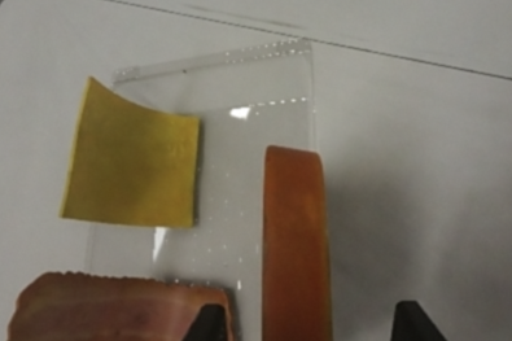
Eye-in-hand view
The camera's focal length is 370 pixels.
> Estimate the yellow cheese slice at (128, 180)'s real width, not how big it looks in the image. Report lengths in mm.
78 millimeters
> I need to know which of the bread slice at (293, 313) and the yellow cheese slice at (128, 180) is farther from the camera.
The yellow cheese slice
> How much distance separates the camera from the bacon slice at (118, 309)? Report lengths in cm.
22 centimeters
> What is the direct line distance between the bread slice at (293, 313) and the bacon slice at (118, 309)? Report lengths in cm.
17 centimeters
